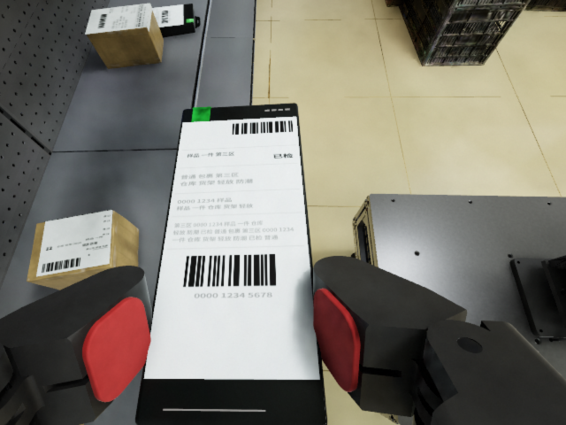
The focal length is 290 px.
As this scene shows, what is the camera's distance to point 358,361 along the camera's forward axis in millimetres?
104

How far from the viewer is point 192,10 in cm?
72.2

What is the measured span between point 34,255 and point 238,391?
1.435 ft

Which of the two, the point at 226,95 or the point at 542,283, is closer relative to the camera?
the point at 542,283

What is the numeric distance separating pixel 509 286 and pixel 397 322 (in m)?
0.795

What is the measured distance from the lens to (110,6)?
2.547 ft

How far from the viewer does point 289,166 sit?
6.75 inches

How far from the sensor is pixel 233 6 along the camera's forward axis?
151.8 centimetres

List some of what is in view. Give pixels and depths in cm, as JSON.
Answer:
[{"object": "flat black box", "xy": [181, 18], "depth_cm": 70.8}, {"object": "brown box", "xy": [121, 26], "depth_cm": 60.2}]

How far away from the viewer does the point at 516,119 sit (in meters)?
1.459

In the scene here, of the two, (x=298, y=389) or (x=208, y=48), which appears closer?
(x=298, y=389)

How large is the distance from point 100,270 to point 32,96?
0.402 metres

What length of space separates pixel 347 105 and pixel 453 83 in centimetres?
55.9

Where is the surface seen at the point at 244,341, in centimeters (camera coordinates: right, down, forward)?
(-1.7, 5.7, 12.9)

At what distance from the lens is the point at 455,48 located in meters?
1.527

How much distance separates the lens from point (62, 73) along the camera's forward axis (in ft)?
2.007

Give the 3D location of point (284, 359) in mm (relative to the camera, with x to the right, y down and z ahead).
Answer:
(0, 63, 125)

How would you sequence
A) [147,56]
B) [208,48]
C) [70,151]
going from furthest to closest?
[208,48], [147,56], [70,151]
